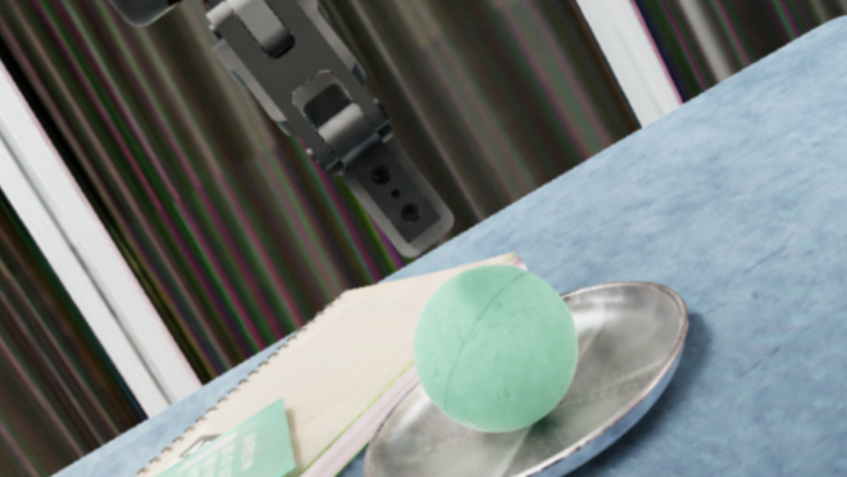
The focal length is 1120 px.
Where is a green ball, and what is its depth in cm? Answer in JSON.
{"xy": [464, 358], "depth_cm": 39.8}
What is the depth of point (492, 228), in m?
0.694
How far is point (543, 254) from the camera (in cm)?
60.2
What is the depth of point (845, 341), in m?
0.373
